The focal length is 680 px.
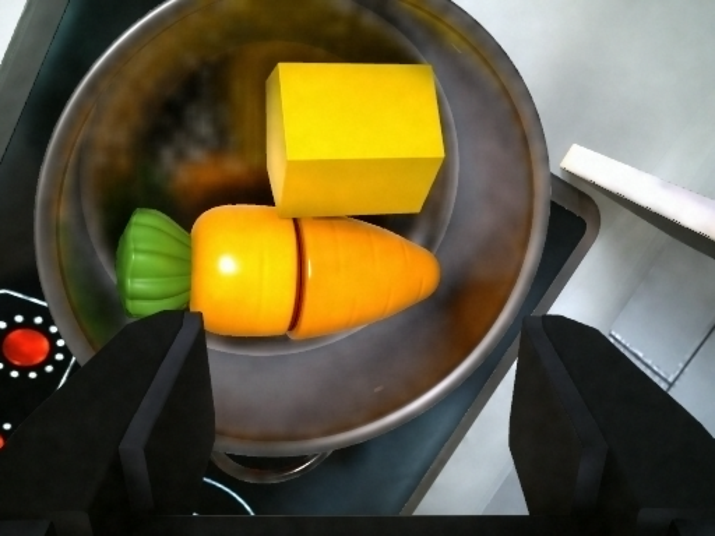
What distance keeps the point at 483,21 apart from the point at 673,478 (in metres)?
0.168

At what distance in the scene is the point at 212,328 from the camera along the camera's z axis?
183 millimetres

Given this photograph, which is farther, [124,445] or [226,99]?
[226,99]

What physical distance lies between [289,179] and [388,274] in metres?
0.041

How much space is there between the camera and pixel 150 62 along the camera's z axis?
0.181 meters

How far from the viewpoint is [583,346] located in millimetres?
100

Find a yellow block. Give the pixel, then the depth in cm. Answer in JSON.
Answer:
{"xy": [327, 124], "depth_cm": 16.6}

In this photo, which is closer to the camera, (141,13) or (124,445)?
(124,445)

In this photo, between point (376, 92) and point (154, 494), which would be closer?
point (154, 494)

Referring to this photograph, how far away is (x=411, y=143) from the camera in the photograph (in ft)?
0.559

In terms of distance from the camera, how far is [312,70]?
0.169 m

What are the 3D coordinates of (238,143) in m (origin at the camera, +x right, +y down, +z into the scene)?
(-0.034, -0.036, 0.197)

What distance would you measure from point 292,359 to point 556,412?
0.137 m

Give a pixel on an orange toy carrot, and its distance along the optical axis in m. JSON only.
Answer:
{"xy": [386, 272], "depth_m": 0.189}

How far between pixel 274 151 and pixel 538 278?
11.7 cm

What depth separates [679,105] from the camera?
0.242m

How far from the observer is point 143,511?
8.3 centimetres

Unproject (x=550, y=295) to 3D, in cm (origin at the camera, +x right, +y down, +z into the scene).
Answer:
(7.2, 1.0, 25.5)

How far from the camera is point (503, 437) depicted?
0.926 ft
